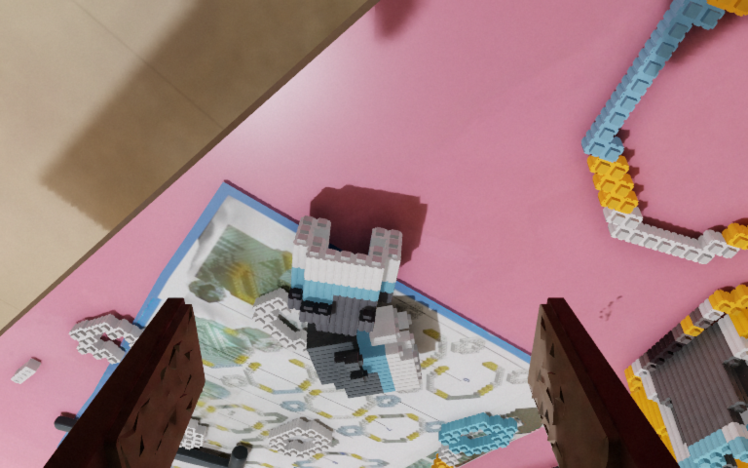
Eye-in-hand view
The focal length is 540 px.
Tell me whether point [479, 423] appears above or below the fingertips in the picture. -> Below.
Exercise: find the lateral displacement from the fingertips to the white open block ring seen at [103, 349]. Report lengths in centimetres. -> Left: 14.2 centimetres.
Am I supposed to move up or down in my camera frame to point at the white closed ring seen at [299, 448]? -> Down.
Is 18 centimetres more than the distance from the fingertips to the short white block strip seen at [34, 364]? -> Nope.
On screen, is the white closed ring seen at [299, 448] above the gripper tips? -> Nope.
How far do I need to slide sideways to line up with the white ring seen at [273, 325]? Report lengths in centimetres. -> Left: 4.6 centimetres.
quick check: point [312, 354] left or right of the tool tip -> Left.
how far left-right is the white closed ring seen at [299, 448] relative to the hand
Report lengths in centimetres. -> Left: 4.6 centimetres.
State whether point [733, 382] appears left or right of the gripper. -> Right.
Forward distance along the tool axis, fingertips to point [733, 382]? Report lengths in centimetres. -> 6.6 centimetres.
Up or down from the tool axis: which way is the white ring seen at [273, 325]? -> Down.
